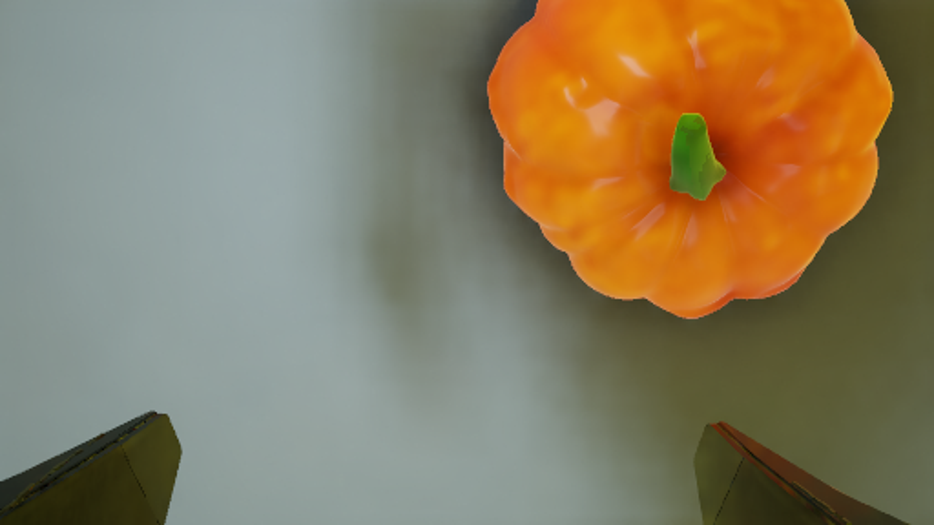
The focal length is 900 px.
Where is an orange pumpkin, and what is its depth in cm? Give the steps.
Location: (670, 210)
Opposite edges: (503, 159), (877, 159)
Span in pixels = 877 − 503 = 374 px
Actual span ≈ 7.4 cm
Depth = focal length × actual span / span in pixels = 900 × 7.4 / 374 = 17.8 cm
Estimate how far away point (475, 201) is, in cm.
22.3
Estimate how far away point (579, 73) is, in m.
0.17
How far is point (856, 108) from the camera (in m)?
0.17
